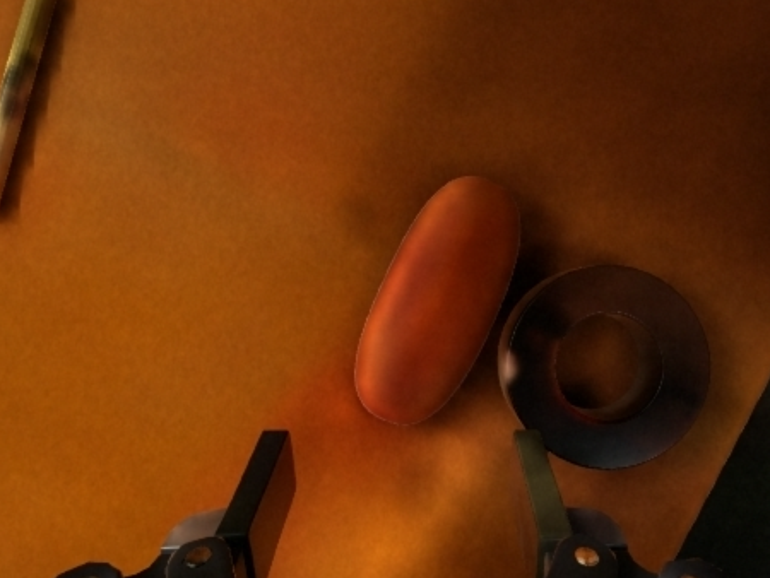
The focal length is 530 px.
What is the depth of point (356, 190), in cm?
18.7
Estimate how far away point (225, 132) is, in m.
0.187
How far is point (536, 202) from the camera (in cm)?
18.7
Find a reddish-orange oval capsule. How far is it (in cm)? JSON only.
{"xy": [414, 313], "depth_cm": 16.4}
